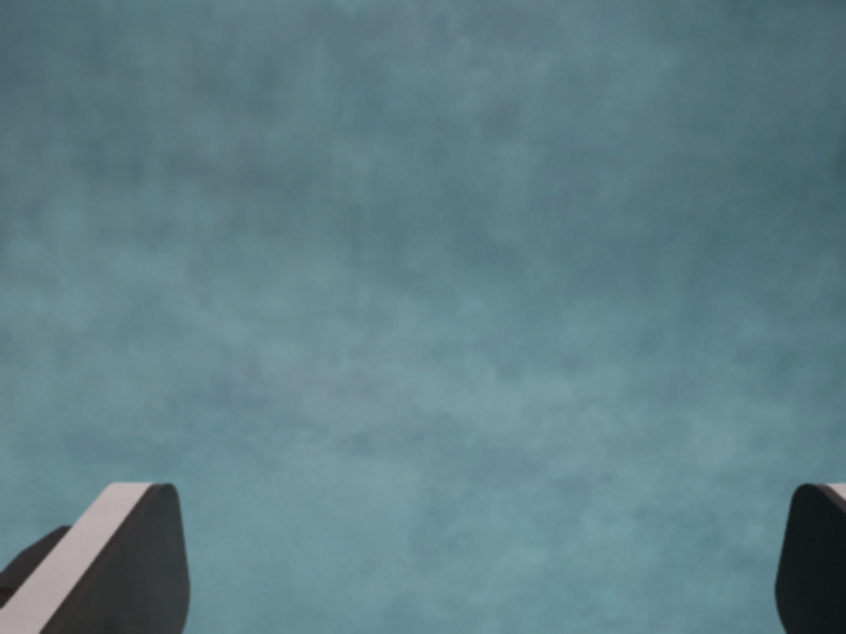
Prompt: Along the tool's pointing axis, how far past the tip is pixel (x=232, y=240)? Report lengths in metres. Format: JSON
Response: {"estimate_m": 0.076}

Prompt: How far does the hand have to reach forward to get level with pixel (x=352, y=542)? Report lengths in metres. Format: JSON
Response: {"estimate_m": 0.076}

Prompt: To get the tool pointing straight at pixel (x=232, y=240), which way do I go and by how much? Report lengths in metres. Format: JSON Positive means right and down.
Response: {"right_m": -0.053, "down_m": -0.026}

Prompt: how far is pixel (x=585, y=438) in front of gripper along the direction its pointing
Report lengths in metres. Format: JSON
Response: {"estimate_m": 0.076}

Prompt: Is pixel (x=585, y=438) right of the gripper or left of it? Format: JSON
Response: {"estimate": "right"}

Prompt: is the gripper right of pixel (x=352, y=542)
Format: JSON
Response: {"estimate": true}

